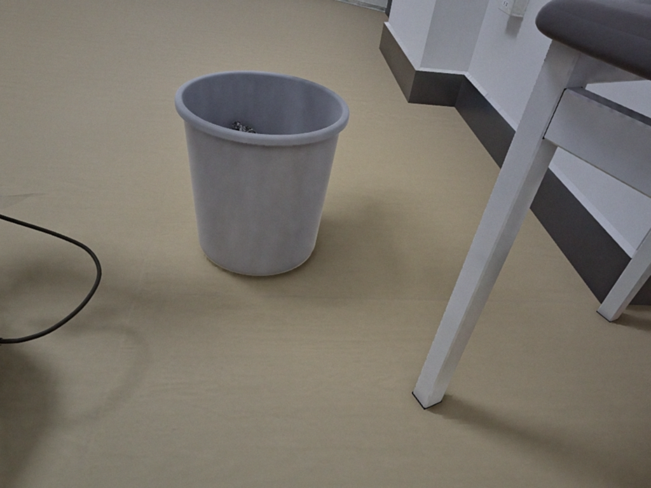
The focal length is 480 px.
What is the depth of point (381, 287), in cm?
72.2
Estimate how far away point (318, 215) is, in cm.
69.6
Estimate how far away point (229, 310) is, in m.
0.646
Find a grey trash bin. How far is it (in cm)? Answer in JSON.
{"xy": [259, 185], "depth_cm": 59.4}
